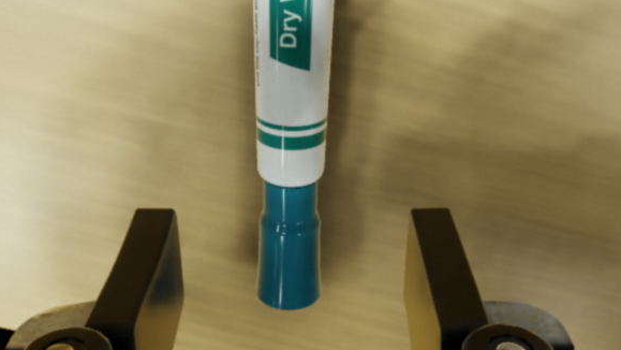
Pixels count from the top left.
The scene depth at the spot at pixel (372, 54) is 17 centimeters.
Depth-wise, of the spot at pixel (254, 309) and the marker at pixel (280, 17), the nearer is the marker at pixel (280, 17).
A straight line from the spot at pixel (254, 309) to the marker at pixel (280, 17) would be 9 centimeters long.
The image puts the spot at pixel (455, 33) at a depth of 17 centimeters.
The camera sees the spot at pixel (224, 197) at a depth of 19 centimeters.
The distance from the camera to the spot at pixel (432, 73) is 18 centimeters.
